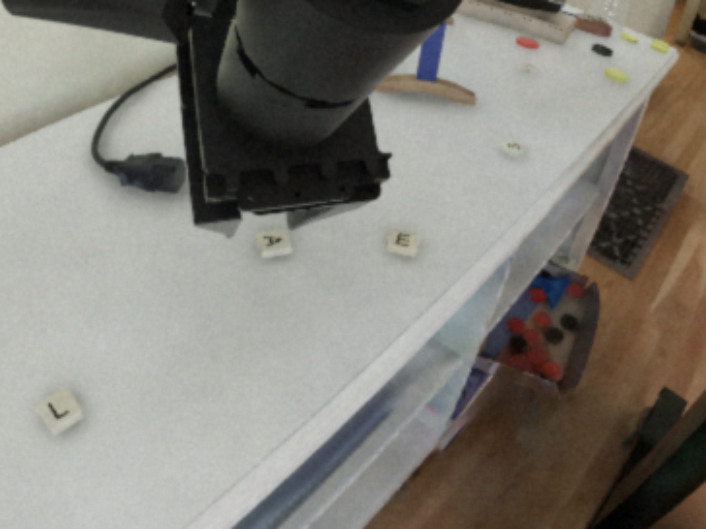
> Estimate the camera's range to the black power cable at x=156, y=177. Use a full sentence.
The distance between the lens and the black power cable at x=156, y=177 is 35.2 cm.
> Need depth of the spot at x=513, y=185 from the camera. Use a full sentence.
Seen from the camera, the spot at x=513, y=185 lies at a depth of 40.8 cm.
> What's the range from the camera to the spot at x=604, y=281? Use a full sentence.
Measured from the camera, the spot at x=604, y=281 is 126.5 cm away.
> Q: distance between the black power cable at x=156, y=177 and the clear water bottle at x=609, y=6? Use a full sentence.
Going straight from the black power cable at x=156, y=177 to the clear water bottle at x=609, y=6 covers 78.6 cm.
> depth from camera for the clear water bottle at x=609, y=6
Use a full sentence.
The camera sees the clear water bottle at x=609, y=6 at a depth of 77.0 cm.
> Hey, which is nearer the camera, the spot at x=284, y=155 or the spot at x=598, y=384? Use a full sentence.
From the camera's viewpoint, the closer of the spot at x=284, y=155 and the spot at x=598, y=384 is the spot at x=284, y=155.
